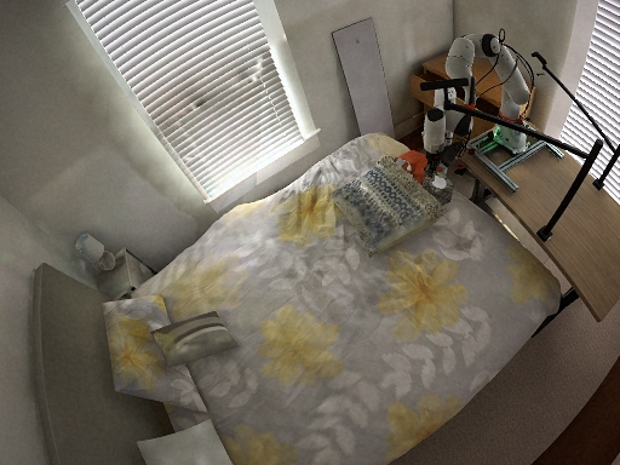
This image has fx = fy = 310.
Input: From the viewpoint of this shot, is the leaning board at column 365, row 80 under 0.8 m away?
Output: no
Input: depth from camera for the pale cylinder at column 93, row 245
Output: 1.60 m
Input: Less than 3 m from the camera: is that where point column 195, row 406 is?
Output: yes
